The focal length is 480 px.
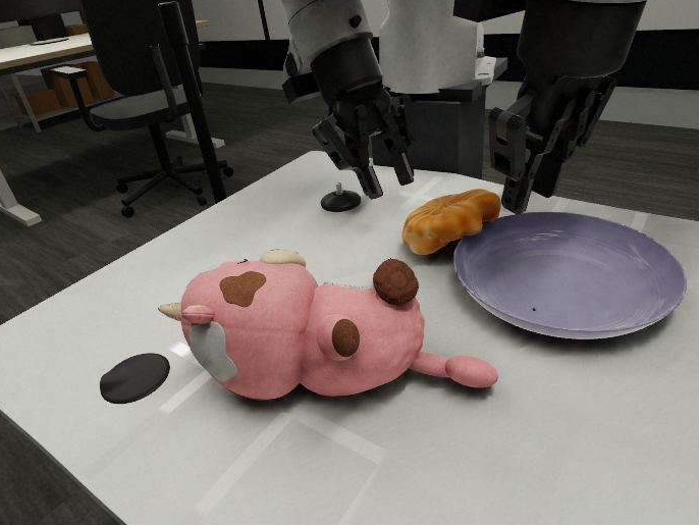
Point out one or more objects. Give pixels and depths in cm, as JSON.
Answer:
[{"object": "purple plate", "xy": [517, 270], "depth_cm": 48.2}, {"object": "pink doll", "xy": [259, 318], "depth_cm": 32.6}]

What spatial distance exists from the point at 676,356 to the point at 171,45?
125.1 centimetres

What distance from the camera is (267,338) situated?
1.067 ft

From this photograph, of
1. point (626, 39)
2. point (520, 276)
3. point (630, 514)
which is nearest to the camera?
point (630, 514)

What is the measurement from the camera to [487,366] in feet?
1.147

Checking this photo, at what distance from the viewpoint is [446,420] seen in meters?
0.348

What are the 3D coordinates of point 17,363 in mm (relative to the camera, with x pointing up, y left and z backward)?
(-95, 312, -451)

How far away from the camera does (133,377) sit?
0.415 m

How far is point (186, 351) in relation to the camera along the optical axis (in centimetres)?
44.0

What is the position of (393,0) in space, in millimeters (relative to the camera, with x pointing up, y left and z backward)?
(357, -60, -647)

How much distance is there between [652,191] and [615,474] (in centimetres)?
212.0

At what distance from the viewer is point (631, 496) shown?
0.289m

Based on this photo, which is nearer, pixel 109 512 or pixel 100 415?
pixel 109 512

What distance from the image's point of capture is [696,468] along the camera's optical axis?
299 millimetres

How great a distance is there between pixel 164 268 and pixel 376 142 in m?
0.372

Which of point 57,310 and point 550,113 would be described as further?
point 57,310

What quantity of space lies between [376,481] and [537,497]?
9.9 centimetres

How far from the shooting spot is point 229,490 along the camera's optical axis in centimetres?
31.9
